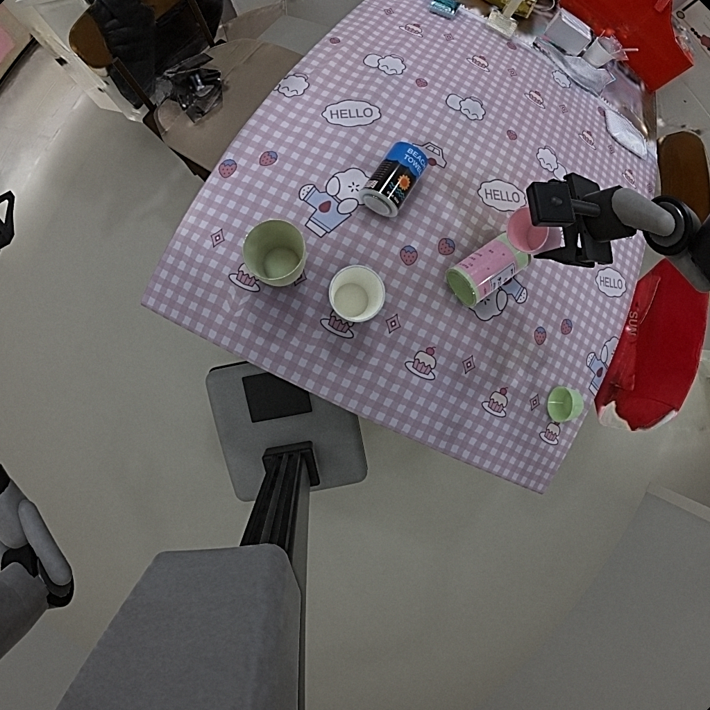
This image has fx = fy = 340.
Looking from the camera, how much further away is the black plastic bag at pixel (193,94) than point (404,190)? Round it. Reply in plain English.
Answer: Approximately 8 inches.
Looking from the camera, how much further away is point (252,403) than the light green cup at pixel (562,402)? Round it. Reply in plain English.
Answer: Approximately 18 inches.
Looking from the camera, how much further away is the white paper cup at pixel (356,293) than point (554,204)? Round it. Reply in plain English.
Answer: Approximately 10 inches.
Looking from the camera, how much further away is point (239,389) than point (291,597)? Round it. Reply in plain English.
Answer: Approximately 30 inches.
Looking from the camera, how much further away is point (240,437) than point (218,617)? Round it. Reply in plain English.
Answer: Approximately 33 inches.
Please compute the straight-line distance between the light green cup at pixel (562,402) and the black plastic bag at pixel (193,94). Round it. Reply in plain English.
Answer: Roughly 46 inches in a straight line.
